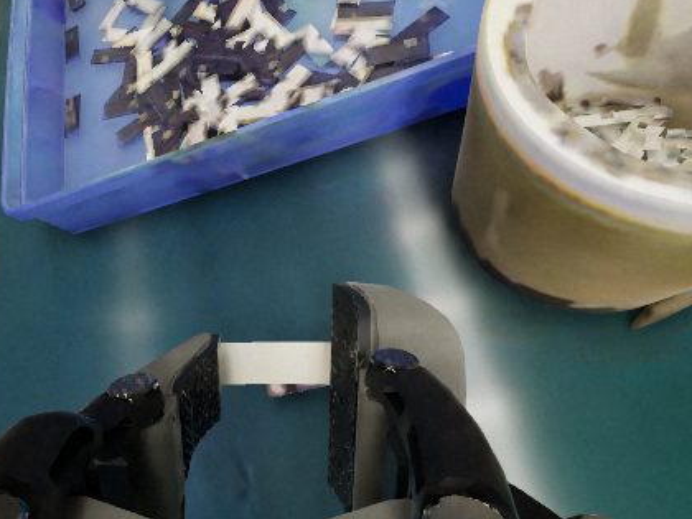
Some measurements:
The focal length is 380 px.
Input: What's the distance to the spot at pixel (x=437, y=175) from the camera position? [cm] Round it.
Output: 21 cm, roughly.
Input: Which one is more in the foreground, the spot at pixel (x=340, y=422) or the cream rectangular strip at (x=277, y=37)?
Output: The spot at pixel (x=340, y=422).
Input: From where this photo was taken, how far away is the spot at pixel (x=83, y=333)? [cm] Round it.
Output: That's 21 cm.
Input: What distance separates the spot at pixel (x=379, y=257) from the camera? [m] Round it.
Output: Maybe 0.20 m.
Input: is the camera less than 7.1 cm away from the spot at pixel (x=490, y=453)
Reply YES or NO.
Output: YES
